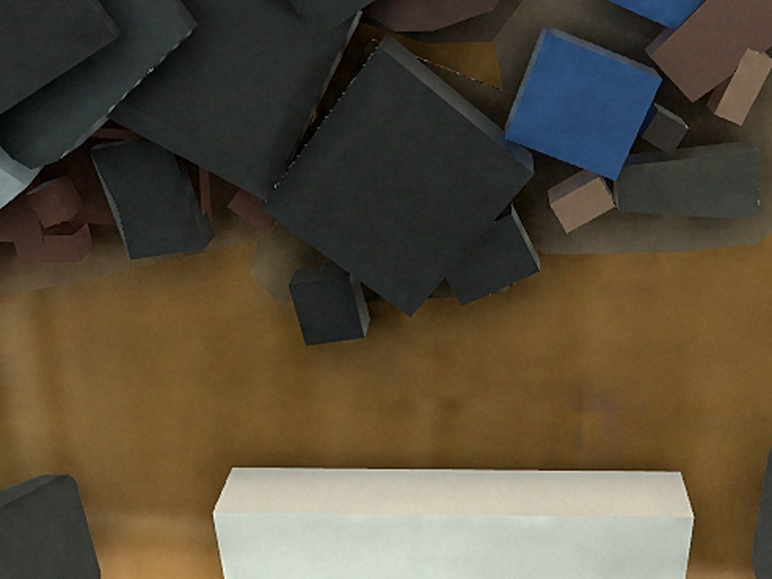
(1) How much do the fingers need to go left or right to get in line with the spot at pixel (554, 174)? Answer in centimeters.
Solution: Right: 1.3 centimeters.
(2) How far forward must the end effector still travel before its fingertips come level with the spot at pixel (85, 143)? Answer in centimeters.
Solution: 0.6 centimeters.
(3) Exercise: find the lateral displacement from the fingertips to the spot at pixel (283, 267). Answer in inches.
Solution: Left: 0.5 inches.
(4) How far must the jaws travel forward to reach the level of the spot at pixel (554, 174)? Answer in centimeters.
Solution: 0.9 centimeters.
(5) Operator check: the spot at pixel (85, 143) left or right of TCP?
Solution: Left.
